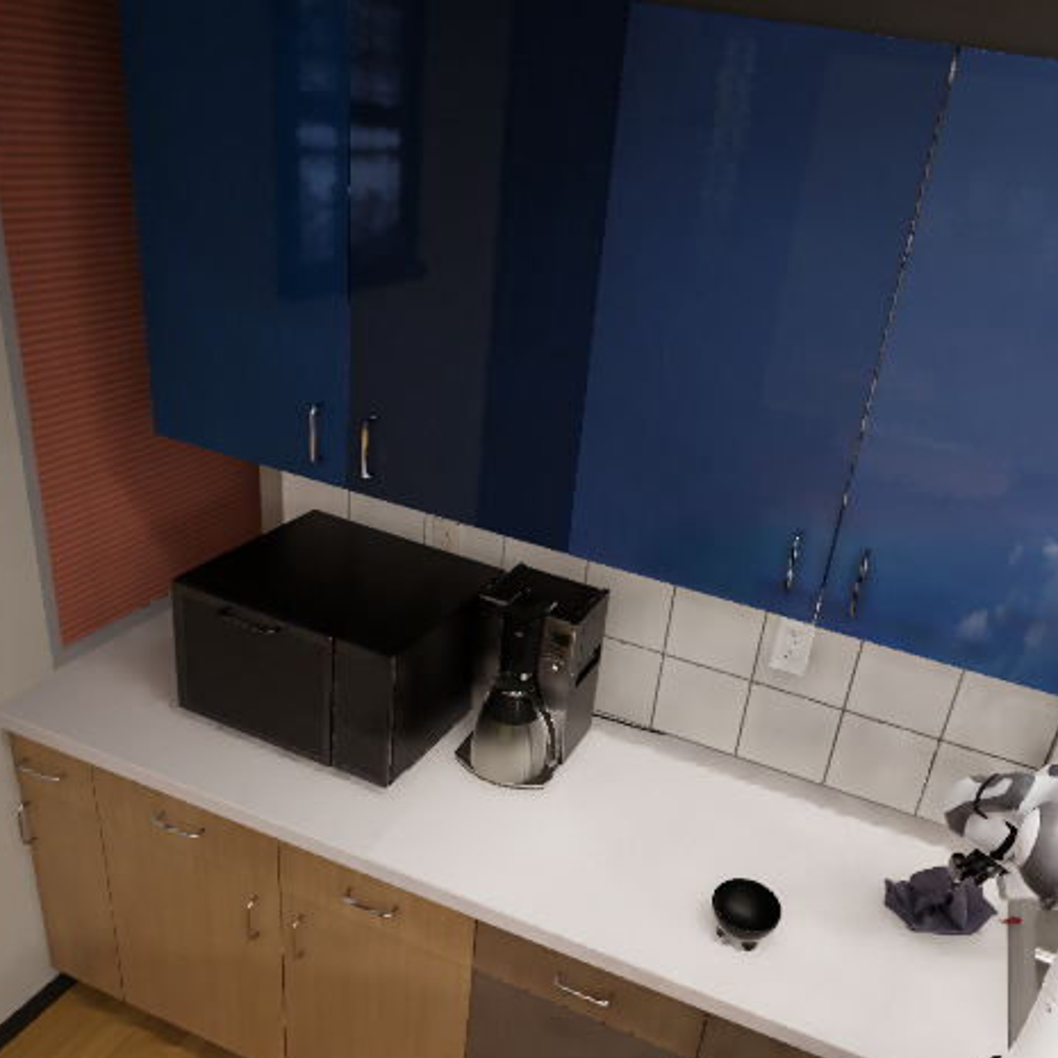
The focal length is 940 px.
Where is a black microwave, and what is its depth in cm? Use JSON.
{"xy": [351, 660], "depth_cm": 171.3}
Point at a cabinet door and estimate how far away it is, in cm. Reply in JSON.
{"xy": [228, 974], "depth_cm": 199.7}
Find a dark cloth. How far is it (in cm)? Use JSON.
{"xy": [922, 890], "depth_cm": 173.0}
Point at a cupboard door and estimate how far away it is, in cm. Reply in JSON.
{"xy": [280, 278], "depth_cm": 159.2}
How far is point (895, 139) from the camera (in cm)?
121.6
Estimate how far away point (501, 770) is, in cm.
187.0
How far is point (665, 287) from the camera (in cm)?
138.2
